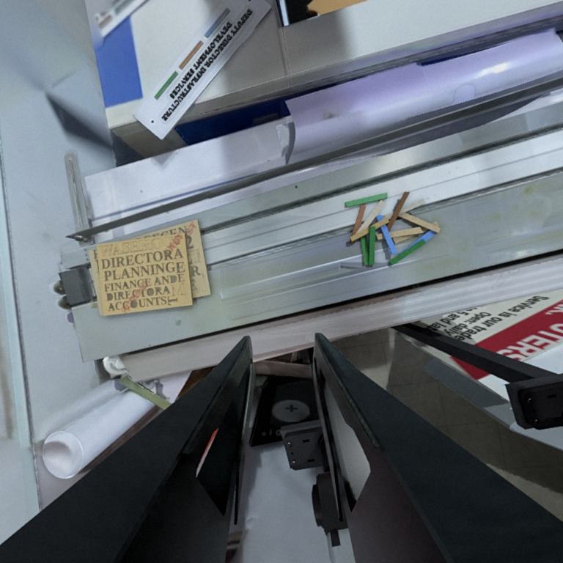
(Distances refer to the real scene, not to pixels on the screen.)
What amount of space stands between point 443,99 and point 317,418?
124.7cm

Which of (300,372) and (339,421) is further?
(300,372)

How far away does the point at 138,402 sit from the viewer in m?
0.505

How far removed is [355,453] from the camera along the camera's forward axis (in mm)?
64

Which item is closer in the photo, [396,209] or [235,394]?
[235,394]

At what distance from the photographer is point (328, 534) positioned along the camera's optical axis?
20.4cm

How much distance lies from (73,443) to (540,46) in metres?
1.461

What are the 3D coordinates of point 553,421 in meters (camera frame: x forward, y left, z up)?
(0.309, -0.496, -0.256)

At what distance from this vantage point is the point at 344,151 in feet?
1.159

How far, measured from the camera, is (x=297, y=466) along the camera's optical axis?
35.0 centimetres

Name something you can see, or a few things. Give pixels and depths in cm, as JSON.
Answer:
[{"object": "white paper roll", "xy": [84, 443], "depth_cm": 37.6}, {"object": "white sign", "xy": [158, 106], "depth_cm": 44.5}]

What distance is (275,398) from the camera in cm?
111.6

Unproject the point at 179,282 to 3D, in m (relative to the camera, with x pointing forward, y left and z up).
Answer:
(0.377, 0.226, -0.002)

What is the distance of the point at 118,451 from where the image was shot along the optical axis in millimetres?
36

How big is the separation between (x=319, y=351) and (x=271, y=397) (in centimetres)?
129.6

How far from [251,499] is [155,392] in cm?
54.3

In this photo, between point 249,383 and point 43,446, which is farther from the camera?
point 43,446
